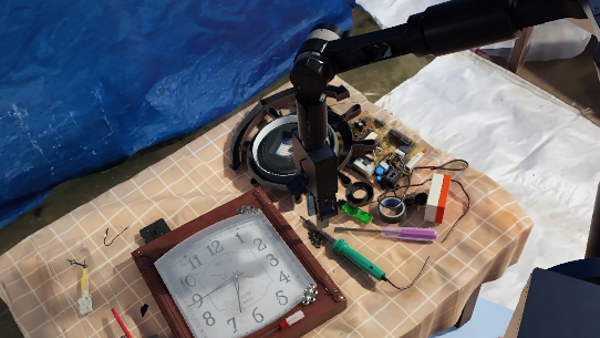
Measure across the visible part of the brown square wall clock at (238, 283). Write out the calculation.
Physical size ≈ 29.5 cm
Edge pixels: (167, 322), (307, 247)
Apparent size = √((307 - 167)² + (322 - 247)²) = 159 px
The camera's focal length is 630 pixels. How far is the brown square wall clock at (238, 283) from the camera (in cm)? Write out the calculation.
Distance = focal length · physical size / apparent size = 630 · 29.5 / 159 = 116.9 cm
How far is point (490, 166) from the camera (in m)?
1.975
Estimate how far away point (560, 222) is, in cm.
181.6
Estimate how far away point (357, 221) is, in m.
1.263
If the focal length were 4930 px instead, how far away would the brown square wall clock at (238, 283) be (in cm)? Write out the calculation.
Distance = focal length · physical size / apparent size = 4930 · 29.5 / 159 = 914.7 cm
